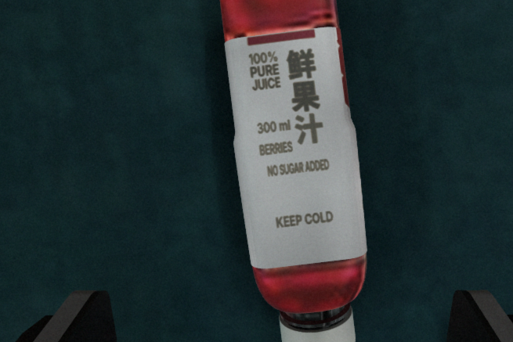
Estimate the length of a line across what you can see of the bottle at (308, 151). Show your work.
Physical size ≈ 5.7 cm
Opposite edges: (235, 160), (357, 145)
Apparent size = √((357 − 235)² + (160 − 145)²) = 123 px
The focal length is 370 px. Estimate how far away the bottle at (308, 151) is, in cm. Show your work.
Depth = focal length × physical size / apparent size = 370 × 5.7 / 123 = 17.1 cm
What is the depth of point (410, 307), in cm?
23.0
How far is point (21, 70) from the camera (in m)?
0.23
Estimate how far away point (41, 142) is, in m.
0.23
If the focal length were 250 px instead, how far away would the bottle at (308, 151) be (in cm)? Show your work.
Depth = focal length × physical size / apparent size = 250 × 5.7 / 123 = 11.6 cm
